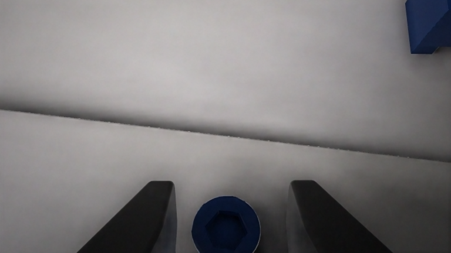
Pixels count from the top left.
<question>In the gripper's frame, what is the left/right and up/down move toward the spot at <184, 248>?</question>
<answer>10 mm to the left, 18 mm down</answer>
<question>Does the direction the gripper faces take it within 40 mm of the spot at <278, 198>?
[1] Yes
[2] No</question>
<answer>1</answer>
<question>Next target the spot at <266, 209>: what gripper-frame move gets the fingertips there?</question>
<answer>8 mm to the right, 13 mm down, 14 mm forward</answer>
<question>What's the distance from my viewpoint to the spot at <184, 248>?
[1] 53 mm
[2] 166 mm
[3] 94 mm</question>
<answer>3</answer>
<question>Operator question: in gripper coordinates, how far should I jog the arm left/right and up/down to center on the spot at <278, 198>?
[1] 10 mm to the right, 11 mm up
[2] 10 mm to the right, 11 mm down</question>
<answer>2</answer>
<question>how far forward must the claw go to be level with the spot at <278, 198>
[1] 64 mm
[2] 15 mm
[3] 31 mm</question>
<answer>2</answer>
